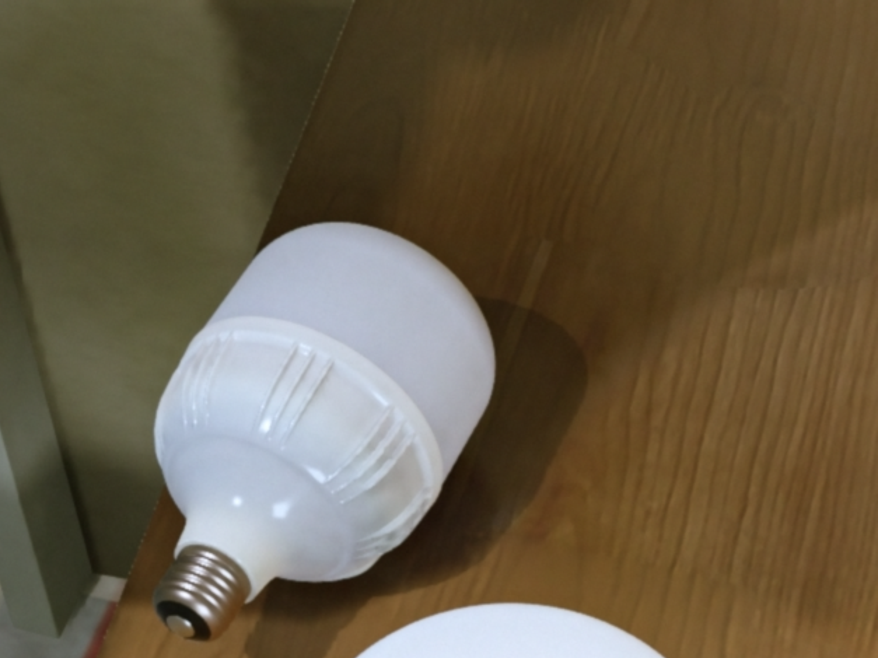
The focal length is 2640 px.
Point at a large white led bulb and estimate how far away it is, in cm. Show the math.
Location: (336, 338)
Edges: (192, 641), (411, 242)
Apparent size = √((411 - 192)² + (641 - 242)²) = 455 px
Actual size ≈ 15.2 cm
Distance from the camera = focal length · actual size / apparent size = 2640 · 15.2 / 455 = 88.2 cm
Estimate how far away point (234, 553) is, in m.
0.831
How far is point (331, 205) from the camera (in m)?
1.007
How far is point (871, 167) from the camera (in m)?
0.997
